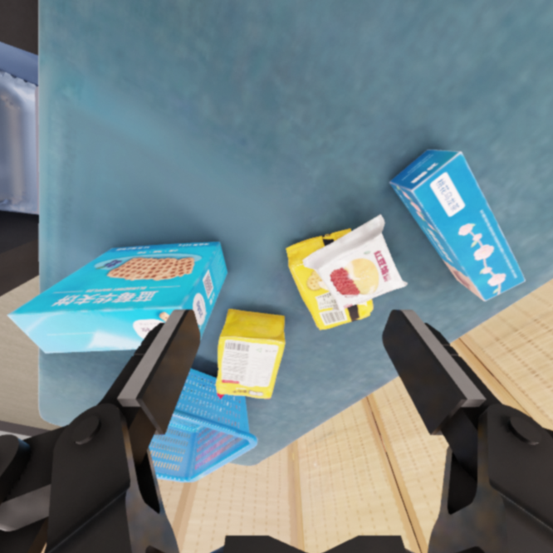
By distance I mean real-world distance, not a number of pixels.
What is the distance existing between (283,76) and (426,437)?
1.182 metres

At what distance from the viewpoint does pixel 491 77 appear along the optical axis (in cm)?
18.9

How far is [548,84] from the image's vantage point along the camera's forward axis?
0.191 m

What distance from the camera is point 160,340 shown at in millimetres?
73

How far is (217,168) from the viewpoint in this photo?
0.238 meters

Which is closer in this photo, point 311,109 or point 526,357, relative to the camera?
point 311,109

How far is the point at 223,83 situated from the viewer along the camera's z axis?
0.194 meters

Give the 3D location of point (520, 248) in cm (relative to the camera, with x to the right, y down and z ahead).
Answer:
(35.6, -4.3, 29.4)

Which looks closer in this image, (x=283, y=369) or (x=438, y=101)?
(x=438, y=101)

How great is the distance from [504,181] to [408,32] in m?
0.204

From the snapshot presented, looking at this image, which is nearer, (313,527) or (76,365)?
(76,365)

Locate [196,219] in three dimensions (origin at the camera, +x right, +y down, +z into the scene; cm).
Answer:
(-10.9, -8.0, 27.4)

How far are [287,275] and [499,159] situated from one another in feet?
0.962

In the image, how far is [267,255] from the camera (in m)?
0.304

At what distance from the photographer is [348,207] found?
262mm

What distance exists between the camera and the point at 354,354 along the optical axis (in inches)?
17.19

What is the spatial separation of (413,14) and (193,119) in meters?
0.225
